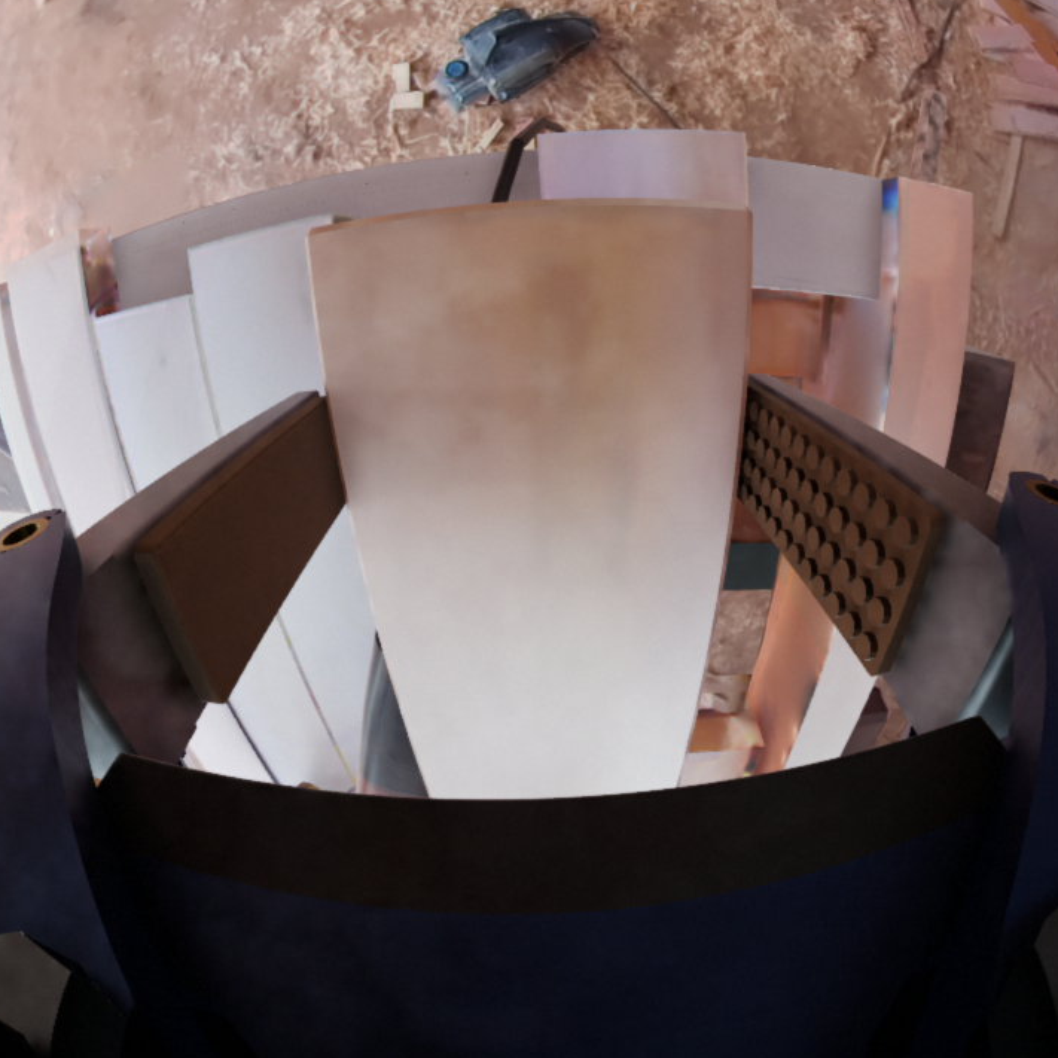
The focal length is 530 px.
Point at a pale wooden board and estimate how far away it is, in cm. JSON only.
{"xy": [582, 357], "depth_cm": 7.8}
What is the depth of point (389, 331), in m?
0.078
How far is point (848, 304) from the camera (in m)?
0.221
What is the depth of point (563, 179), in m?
0.161
